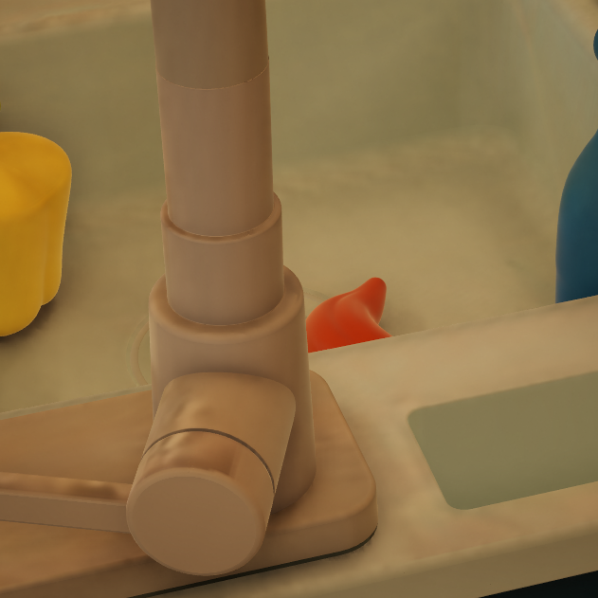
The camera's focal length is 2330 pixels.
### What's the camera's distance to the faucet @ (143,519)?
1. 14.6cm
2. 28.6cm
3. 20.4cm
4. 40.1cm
4

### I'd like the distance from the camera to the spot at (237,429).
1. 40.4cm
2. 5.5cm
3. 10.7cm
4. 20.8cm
1

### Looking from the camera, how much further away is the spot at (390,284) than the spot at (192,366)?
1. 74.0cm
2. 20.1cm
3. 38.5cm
2

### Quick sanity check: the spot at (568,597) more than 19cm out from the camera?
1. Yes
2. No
1

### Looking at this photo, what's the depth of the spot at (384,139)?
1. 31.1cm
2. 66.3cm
2

